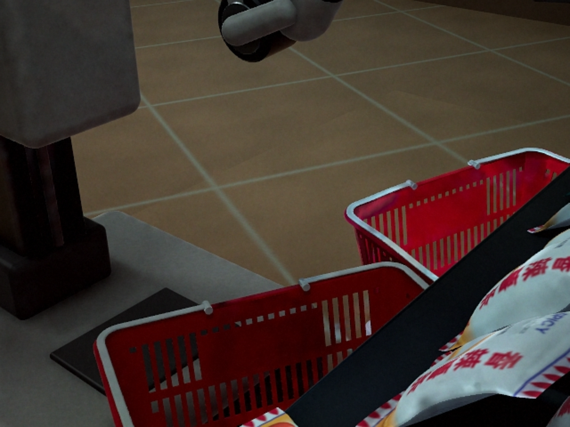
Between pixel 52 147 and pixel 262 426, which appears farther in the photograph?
pixel 52 147

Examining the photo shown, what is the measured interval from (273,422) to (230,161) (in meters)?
1.525

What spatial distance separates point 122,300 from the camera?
3.729ft

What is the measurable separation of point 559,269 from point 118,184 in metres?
1.502

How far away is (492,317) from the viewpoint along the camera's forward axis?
0.579 meters

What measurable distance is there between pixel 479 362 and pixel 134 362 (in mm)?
482

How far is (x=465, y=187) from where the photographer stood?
1.157 metres

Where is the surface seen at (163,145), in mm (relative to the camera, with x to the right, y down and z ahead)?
(-320, -179, 2120)

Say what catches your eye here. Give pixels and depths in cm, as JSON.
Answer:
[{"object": "white snack bag", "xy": [536, 357], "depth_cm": 45.6}, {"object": "red basket", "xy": [532, 179], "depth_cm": 121.6}]

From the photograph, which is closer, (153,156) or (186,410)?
(186,410)

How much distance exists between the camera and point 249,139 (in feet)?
7.033

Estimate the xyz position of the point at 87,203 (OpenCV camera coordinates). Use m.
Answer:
(-0.449, -0.023, 1.835)

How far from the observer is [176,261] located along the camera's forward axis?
122.6cm

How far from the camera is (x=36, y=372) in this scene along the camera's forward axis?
1001mm

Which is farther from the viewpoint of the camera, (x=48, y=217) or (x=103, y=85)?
(x=48, y=217)

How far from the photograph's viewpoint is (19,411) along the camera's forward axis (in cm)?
93.8

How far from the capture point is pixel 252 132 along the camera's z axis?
7.157 ft

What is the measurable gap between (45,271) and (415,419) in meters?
0.719
